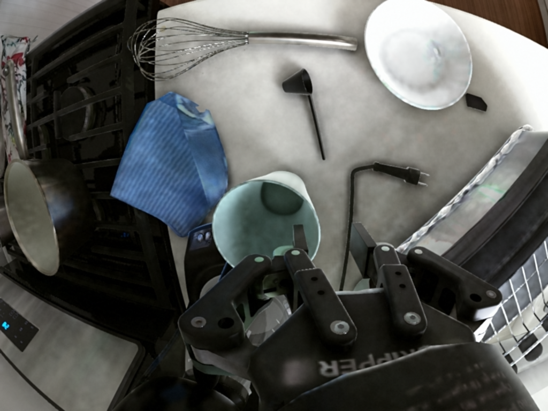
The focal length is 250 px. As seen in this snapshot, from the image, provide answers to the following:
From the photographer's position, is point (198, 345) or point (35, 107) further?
point (35, 107)

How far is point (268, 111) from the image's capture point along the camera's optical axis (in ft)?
0.94

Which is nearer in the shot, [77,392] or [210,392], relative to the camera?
[210,392]

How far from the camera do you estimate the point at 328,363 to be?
2.42 inches

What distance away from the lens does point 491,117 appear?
0.767 feet

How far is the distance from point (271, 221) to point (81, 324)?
399 millimetres

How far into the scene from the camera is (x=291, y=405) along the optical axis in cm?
4.0

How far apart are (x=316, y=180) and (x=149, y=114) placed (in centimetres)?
23.3

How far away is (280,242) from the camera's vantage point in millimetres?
258

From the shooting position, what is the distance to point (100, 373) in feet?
0.80

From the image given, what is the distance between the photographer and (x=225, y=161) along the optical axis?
1.016ft

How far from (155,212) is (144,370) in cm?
25.0

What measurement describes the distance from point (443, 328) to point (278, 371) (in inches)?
2.36

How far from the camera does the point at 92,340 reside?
29.3cm

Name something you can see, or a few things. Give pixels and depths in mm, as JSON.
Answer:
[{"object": "blue cloth", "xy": [178, 162], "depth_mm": 303}, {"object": "pot", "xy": [62, 215], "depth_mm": 254}, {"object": "white bowl", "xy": [415, 59], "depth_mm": 230}, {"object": "black measuring scoop", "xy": [304, 82], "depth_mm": 266}, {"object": "steel whisk", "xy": [292, 39], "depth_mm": 234}, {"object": "black stove grate", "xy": [69, 27], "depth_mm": 243}]

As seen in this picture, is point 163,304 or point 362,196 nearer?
point 362,196

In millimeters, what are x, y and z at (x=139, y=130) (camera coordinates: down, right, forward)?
(-99, -176, 283)

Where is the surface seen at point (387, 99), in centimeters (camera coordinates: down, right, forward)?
(-12.8, 13.7, 25.8)
